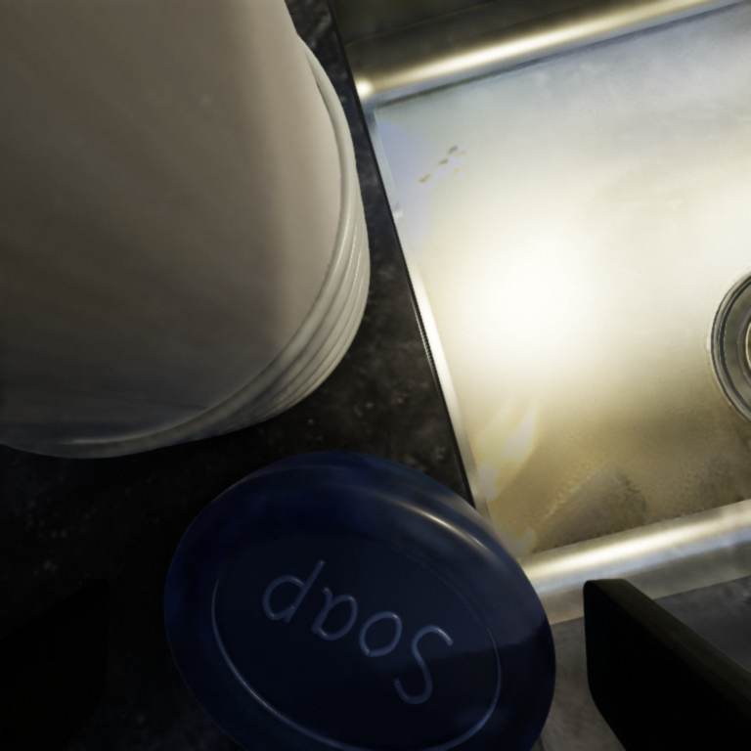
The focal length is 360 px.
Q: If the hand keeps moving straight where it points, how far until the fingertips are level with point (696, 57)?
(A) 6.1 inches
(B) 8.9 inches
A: A
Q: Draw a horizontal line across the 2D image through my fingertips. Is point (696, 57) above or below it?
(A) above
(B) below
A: A
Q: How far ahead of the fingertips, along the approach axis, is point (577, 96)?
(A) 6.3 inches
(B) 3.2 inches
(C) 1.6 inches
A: A
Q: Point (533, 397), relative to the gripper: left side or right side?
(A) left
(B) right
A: B
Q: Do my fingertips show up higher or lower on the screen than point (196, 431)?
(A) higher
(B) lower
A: B
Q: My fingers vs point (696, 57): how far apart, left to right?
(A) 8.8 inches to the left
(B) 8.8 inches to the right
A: B
